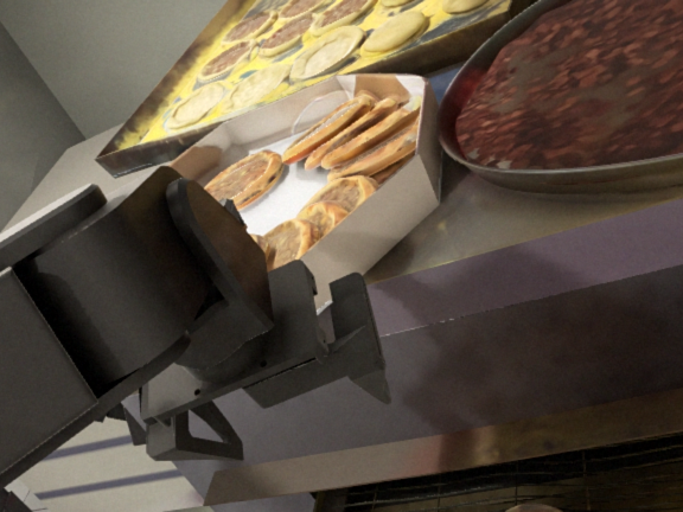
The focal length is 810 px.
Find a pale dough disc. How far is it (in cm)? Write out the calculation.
Location: (414, 21)
Edge pixels: (360, 52), (424, 16)
Span in pixels = √((424 - 360)² + (52 - 16)²) = 73 px
Real span ≈ 8.3 cm
Depth = focal length × real span / span in pixels = 810 × 8.3 / 73 = 92.1 cm
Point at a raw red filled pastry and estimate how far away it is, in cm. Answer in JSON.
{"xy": [265, 21], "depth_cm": 131.8}
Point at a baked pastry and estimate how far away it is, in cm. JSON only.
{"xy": [380, 133], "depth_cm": 69.8}
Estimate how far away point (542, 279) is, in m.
0.56
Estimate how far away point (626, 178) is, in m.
0.51
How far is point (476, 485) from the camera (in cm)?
74.1
